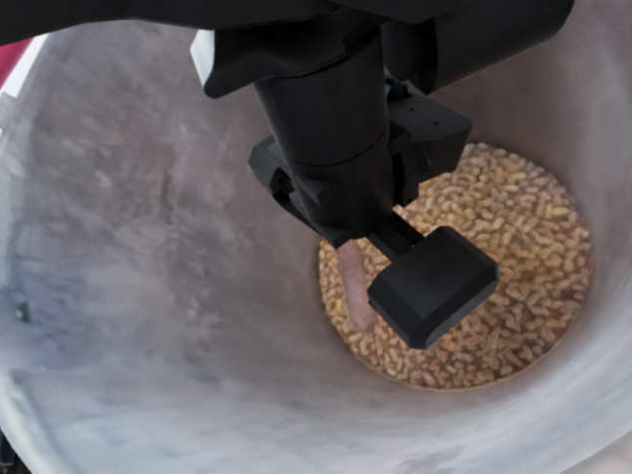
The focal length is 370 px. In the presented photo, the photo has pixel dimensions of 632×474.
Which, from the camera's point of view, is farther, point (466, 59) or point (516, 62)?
point (516, 62)

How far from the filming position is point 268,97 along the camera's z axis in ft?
0.489

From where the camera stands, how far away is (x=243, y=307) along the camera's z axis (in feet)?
0.955

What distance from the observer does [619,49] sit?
186 mm

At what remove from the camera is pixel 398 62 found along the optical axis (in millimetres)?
167

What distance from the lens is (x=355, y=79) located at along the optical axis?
0.461 ft

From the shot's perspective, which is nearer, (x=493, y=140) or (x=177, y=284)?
(x=177, y=284)

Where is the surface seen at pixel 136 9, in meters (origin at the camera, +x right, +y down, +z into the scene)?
(-0.049, -0.062, 0.101)

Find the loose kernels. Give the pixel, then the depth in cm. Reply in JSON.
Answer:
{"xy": [569, 241], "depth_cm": 32.3}

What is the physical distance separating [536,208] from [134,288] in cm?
33.9

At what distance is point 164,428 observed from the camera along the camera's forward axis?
0.450 ft

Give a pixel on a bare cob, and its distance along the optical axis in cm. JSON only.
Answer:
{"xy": [358, 280], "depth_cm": 39.9}

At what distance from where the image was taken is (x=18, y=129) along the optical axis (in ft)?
0.635

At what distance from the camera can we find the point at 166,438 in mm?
130

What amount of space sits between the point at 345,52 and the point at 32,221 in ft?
0.569

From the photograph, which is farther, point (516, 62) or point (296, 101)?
point (516, 62)

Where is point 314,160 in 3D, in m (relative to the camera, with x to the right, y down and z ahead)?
(-0.001, -0.035, 0.169)

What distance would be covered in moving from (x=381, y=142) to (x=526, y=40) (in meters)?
0.071

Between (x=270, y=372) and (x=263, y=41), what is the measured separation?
7.63 inches
